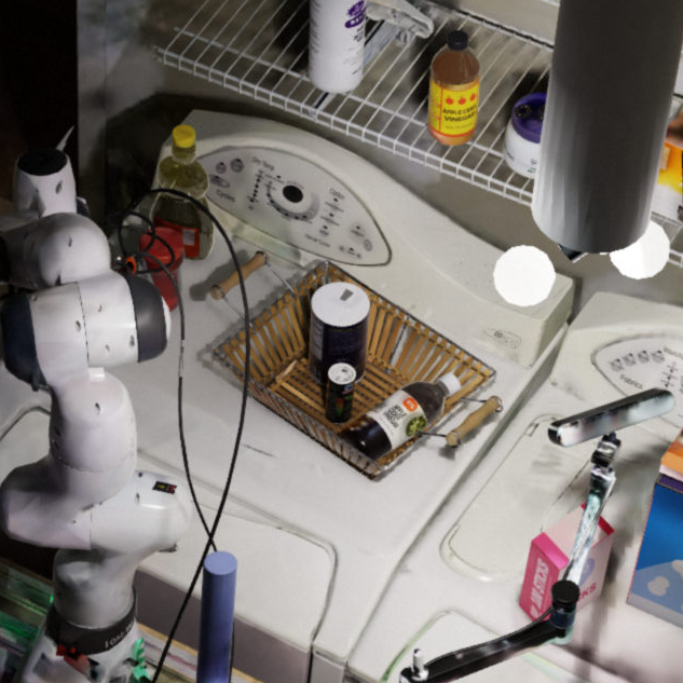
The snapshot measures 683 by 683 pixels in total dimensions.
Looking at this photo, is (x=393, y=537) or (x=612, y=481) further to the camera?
(x=393, y=537)

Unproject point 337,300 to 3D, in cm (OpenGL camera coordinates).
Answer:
(-0.6, 5.9, -454.1)

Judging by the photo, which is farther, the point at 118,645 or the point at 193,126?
the point at 193,126

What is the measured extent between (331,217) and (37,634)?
2.700 ft

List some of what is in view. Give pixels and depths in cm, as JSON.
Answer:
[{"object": "slatted basket", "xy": [365, 403], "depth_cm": 459.4}, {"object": "black-capped bottle", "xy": [451, 127], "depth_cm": 449.4}]

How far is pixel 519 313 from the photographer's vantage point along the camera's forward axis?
15.232 ft

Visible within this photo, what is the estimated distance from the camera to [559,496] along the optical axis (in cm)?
449.0

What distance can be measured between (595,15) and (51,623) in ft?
5.734

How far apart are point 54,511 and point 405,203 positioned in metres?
0.920

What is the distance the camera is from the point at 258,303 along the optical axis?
186.11 inches

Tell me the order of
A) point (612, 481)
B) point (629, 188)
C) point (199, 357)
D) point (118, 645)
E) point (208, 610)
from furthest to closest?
1. point (199, 357)
2. point (118, 645)
3. point (612, 481)
4. point (208, 610)
5. point (629, 188)

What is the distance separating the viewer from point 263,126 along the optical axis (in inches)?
188.43

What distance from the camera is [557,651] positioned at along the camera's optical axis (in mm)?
4322

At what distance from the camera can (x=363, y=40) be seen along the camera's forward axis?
4.542m

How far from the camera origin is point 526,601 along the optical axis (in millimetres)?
4343

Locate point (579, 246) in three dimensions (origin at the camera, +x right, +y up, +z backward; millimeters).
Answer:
(227, 90, -2997)

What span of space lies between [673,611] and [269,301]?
2.673ft

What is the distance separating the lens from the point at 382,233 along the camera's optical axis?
4.702m
